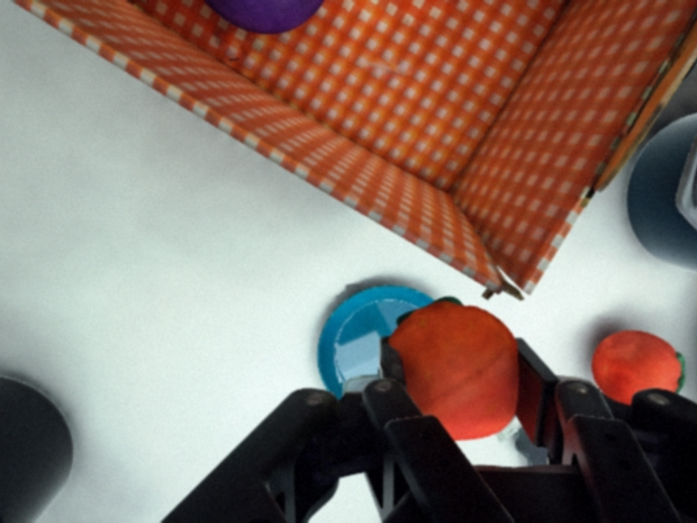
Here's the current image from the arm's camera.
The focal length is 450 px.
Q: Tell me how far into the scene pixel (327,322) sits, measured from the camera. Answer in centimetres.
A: Roughly 30.4cm.
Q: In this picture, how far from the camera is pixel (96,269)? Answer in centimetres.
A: The depth is 30.7cm.
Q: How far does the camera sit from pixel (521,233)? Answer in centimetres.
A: Close to 19.2cm.
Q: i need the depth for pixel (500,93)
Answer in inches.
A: It's about 9.7in away.
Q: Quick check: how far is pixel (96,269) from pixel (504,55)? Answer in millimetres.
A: I'd say 285mm.
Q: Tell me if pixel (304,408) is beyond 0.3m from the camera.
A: no
